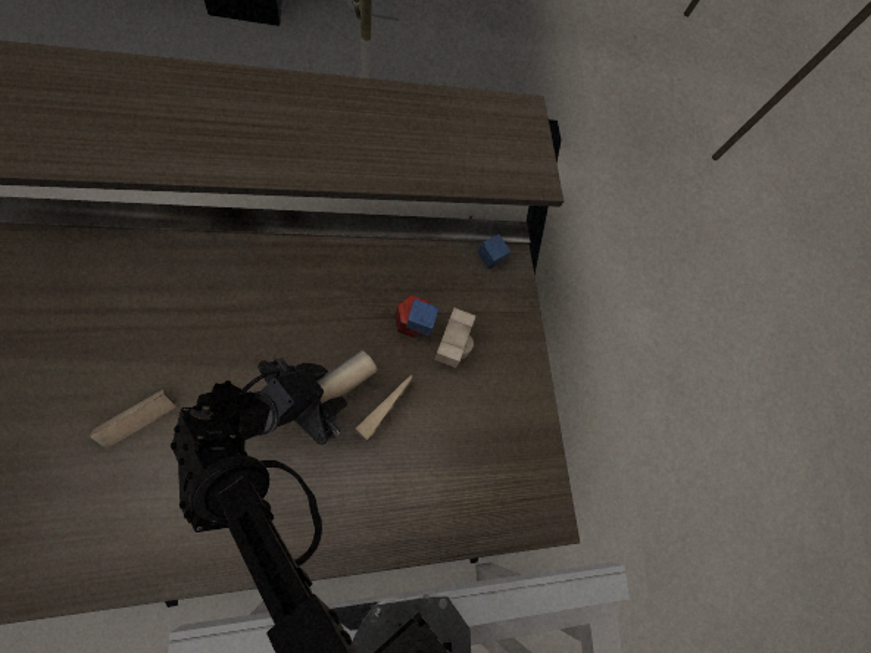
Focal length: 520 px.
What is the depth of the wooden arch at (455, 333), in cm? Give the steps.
True span ≈ 6.6 cm
Opposite edges: (445, 363), (464, 311)
Span in the image = √((464 − 445)² + (363 − 311)²) = 55 px
Depth = focal length × true span / span in the image = 520 × 6.6 / 55 = 62.4 cm
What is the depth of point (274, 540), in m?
0.310
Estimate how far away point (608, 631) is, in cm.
67.5
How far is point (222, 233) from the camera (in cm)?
63.7
